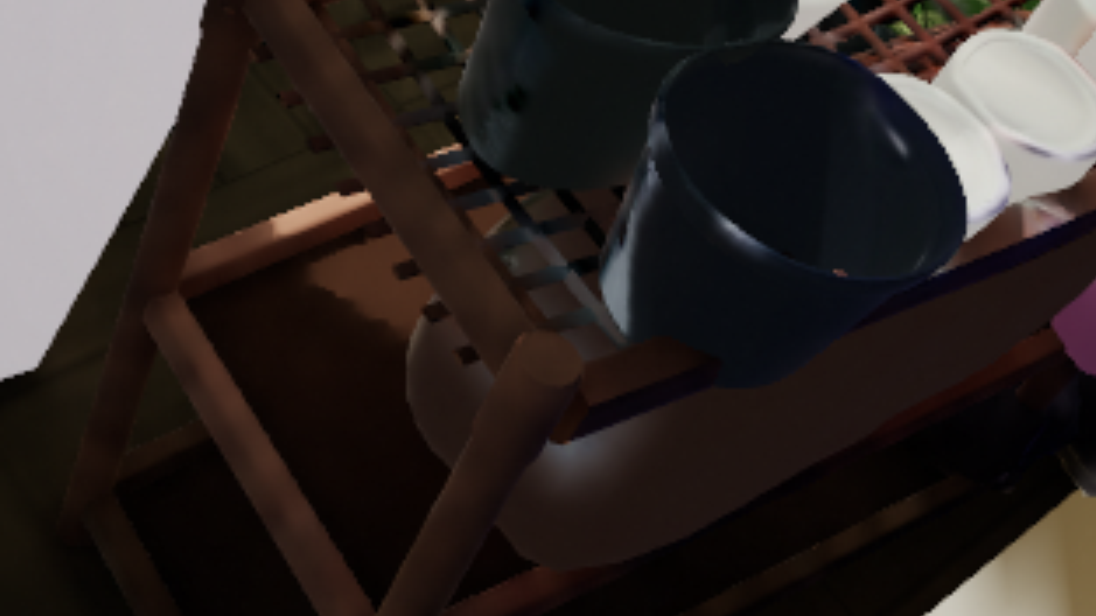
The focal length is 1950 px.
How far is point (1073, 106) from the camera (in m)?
0.655
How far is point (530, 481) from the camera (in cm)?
61.9
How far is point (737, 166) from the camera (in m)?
0.607
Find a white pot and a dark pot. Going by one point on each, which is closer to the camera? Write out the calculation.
White pot: pixel (1052, 113), depth ≈ 65.0 cm
Dark pot: pixel (870, 176), depth ≈ 58.4 cm
Comparison: 58.4 < 65.0
Closer to the camera: dark pot
